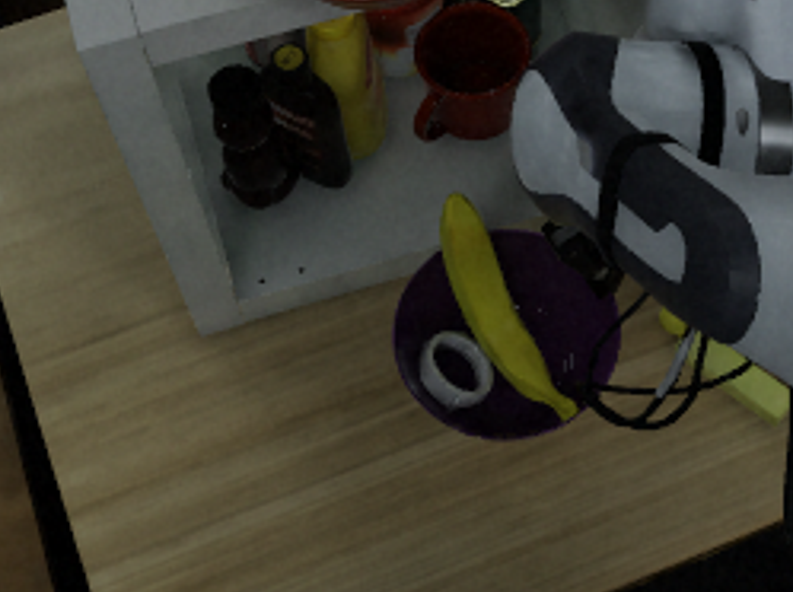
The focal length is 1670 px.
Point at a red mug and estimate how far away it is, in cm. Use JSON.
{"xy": [463, 100], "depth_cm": 132.0}
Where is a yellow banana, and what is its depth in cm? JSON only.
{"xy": [507, 351], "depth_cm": 116.0}
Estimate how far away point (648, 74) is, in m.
0.830
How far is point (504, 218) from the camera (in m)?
1.355
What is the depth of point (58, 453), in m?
1.309
